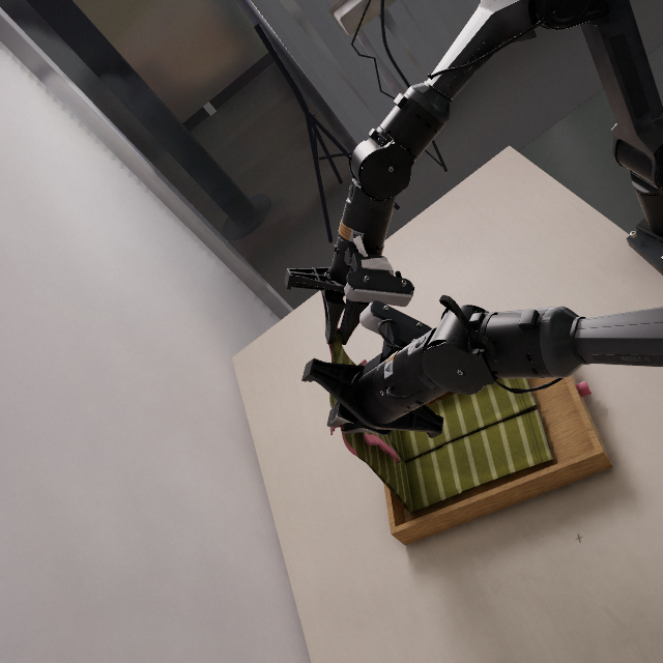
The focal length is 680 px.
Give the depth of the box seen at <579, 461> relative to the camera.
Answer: 31.9 in.
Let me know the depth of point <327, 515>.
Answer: Its depth is about 40.5 in.
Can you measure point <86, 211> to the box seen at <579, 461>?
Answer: About 37.0 in, straight-line.
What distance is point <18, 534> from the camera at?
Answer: 23.7 in.
